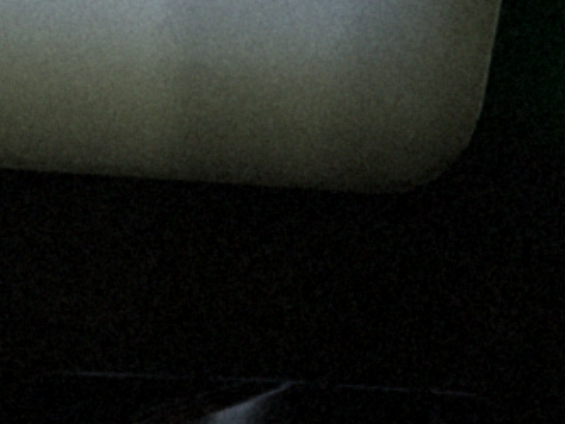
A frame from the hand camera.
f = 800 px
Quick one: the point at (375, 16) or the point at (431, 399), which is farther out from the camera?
The point at (431, 399).
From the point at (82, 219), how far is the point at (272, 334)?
About 0.024 meters.
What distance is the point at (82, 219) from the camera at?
About 0.086 meters.
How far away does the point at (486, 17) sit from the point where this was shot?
About 0.086 meters.
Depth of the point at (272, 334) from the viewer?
About 0.090 meters.
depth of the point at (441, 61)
About 0.088 meters.
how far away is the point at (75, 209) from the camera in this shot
About 0.088 meters.
